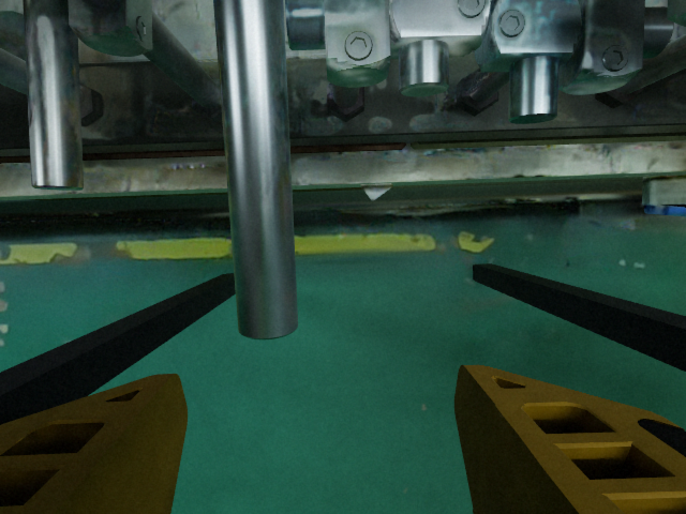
Can you tell how far the grey metal cylinder seen at (253, 78) is from the camera? Reply in plain English.
Answer: It's 5.8 in away.
Can you tell how far the spot at (243, 8) is from the camera? Reply in plain English.
Answer: It's 5.6 in away.
Can you tell how far the spot at (134, 507) is from the camera? Reply in plain English.
Answer: It's 2.7 in away.
Can you tell how far the spot at (281, 331) is from the camera? Reply in plain English.
Answer: It's 6.6 in away.
Can you tell how far the spot at (28, 497) is from the camera? Reply in plain English.
Answer: It's 2.4 in away.
Can you tell how far the spot at (662, 431) is from the camera? Reply in plain English.
Answer: It's 2.5 in away.
Find which of the spot at (554, 471) and the spot at (489, 441) lies farther from the camera. Reply in plain English.
Answer: The spot at (489, 441), I'd say.
Give an estimate of the distance between the spot at (28, 497) and the grey metal cylinder seen at (253, 78). Reply in plain English.
Answer: 5.1 in
